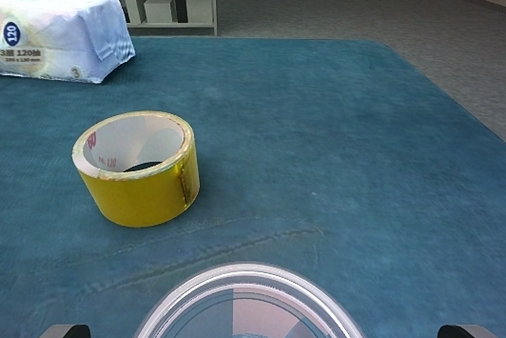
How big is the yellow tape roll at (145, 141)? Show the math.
Actual size ≈ 8.2 cm
Edges: (81, 176), (196, 162)
Apparent size = sqrt((196 - 81)^2 + (176 - 162)^2) = 116 px
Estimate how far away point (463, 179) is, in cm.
25.0
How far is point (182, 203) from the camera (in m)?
0.214
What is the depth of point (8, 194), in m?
0.237
